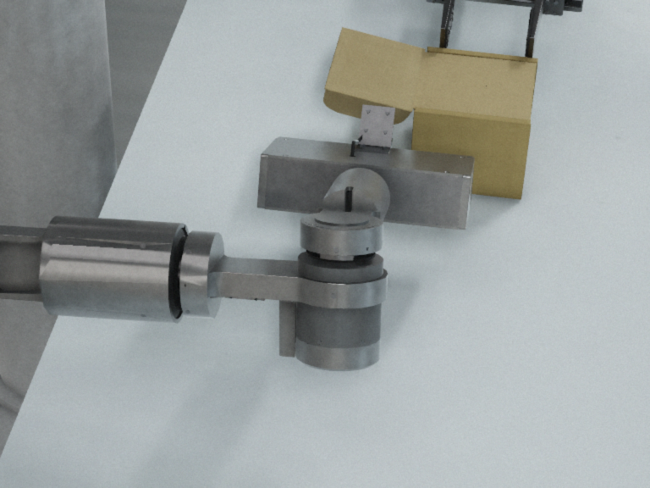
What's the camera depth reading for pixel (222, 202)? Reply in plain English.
138 cm, roughly.

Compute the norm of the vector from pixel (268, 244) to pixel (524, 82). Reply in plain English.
Just about 27 cm.

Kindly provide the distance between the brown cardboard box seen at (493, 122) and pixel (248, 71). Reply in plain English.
They're about 30 cm apart.

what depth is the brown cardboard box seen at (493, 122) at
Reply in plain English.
Somewhere near 134 cm.

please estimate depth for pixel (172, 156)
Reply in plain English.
I'd estimate 143 cm.

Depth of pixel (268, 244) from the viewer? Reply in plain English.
Somewhere near 134 cm.

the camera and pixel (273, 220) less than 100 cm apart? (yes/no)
no

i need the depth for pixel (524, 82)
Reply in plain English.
139 cm.

